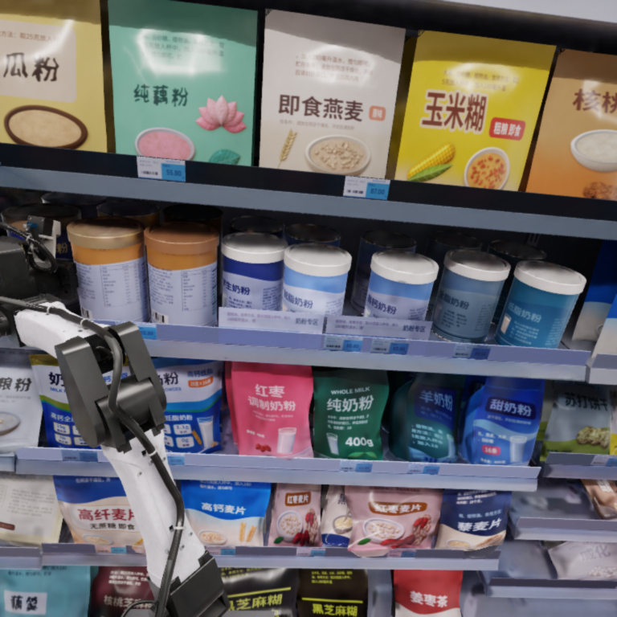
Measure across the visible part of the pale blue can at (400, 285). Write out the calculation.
Actual size ~ 11.9 cm
Edge pixels: (369, 281), (431, 290)
Size in the image = sqrt((431 - 369)**2 + (290 - 281)**2) = 63 px
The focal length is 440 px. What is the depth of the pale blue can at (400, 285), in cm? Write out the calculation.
Depth = focal length * actual size / size in the image = 440 * 11.9 / 63 = 83.1 cm
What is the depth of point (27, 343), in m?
0.621
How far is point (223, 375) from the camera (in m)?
1.107
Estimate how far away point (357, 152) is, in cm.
72.5
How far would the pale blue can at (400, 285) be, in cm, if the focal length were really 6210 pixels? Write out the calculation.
Depth = focal length * actual size / size in the image = 6210 * 11.9 / 63 = 1173.0 cm
